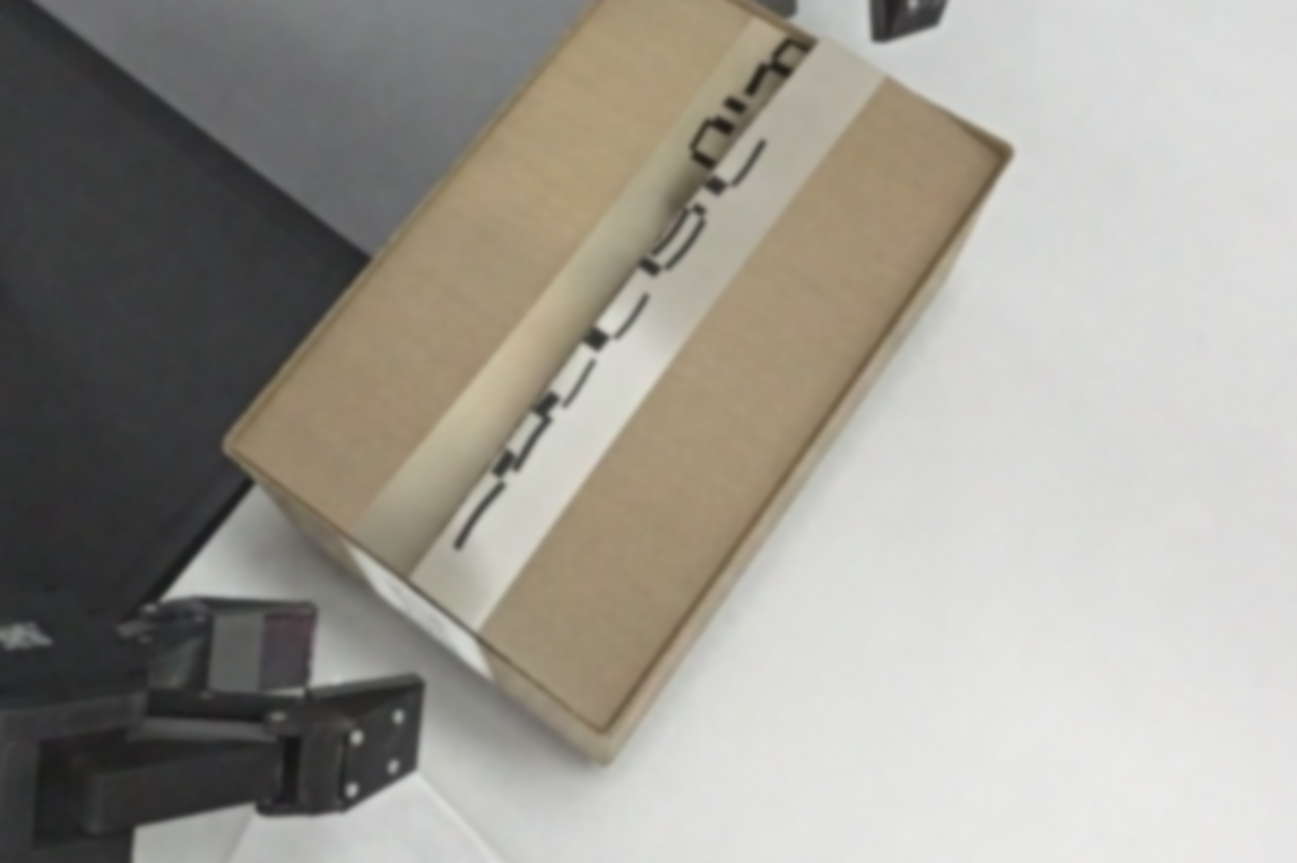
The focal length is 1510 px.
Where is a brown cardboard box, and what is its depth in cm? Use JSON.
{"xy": [489, 367], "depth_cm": 45.5}
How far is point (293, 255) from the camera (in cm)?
123.1
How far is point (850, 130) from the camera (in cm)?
47.0
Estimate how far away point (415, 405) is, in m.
0.452
